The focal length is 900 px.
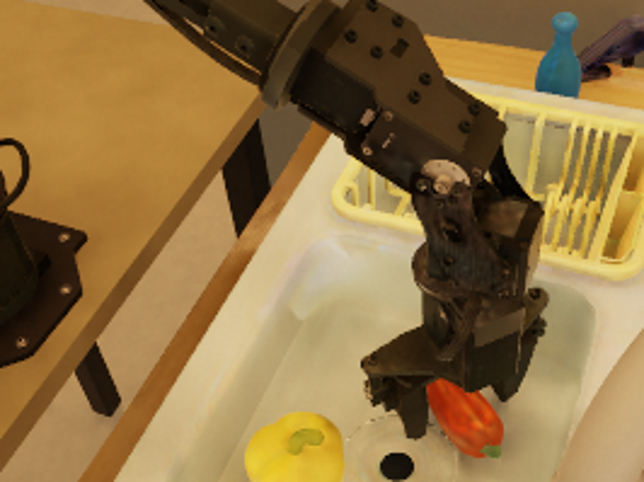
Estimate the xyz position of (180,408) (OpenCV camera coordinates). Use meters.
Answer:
(-0.069, 0.082, 0.445)

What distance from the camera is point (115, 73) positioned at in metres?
0.844

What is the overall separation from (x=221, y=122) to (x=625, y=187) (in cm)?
35.6

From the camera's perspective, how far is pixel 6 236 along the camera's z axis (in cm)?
60.7

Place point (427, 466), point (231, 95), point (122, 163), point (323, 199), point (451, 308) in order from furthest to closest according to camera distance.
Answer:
point (231, 95), point (122, 163), point (323, 199), point (427, 466), point (451, 308)

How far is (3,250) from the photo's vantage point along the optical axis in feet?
1.987

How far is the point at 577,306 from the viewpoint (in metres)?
0.479

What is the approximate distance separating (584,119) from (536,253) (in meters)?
0.210

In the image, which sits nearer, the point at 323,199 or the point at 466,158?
the point at 466,158

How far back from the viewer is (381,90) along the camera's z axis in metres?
0.340

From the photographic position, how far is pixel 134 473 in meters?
0.422

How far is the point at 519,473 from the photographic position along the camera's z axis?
1.528ft

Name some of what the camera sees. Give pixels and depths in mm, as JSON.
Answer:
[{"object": "blue bottle", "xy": [555, 66], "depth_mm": 631}, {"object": "yellow dish rack", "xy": [623, 214], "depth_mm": 524}]

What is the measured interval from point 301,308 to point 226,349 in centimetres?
6.5

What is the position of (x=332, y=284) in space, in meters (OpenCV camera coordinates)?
(0.007, 0.026, 0.545)

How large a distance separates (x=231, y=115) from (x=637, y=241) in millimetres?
405

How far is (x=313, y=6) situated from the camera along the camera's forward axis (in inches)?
13.43

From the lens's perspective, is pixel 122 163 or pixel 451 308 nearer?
pixel 451 308
